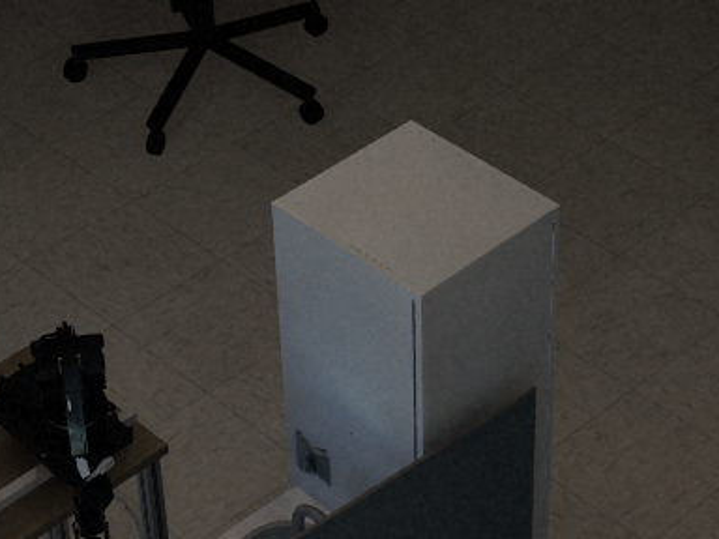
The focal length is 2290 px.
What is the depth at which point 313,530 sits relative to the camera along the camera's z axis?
10.562 feet

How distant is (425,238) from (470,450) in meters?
0.342

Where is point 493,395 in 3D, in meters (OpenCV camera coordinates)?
(0.202, 0.191, 3.449)

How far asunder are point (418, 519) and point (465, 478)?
9.8 centimetres

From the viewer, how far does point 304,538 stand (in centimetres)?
321.2

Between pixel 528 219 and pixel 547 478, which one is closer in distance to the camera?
pixel 528 219

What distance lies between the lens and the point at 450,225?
10.851ft

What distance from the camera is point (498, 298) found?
131.35 inches

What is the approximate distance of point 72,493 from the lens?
3.587m

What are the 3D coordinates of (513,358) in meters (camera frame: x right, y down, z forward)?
(0.233, 0.134, 3.443)

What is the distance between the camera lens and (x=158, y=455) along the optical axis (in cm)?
366.2

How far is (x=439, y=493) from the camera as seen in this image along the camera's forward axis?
339.9 cm

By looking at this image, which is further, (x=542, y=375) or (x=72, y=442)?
(x=542, y=375)

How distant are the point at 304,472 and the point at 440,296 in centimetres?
54.3

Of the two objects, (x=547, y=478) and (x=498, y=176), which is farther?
(x=547, y=478)

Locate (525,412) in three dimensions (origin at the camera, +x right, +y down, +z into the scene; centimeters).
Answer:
(25.1, 21.7, 345.9)

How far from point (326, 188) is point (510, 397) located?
1.423 feet

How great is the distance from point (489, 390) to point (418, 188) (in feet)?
1.068

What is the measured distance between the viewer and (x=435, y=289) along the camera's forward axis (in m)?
3.204

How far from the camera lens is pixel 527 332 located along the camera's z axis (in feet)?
11.271

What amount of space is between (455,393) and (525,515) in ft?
1.092
